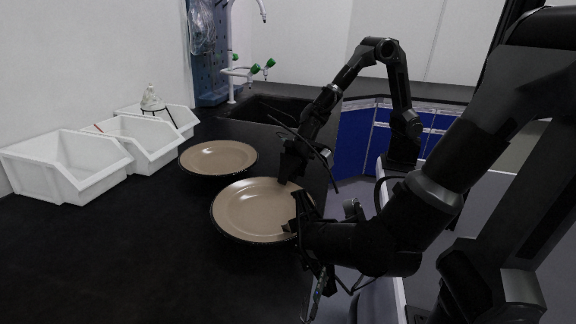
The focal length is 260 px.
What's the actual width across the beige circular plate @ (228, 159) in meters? About 0.220m.
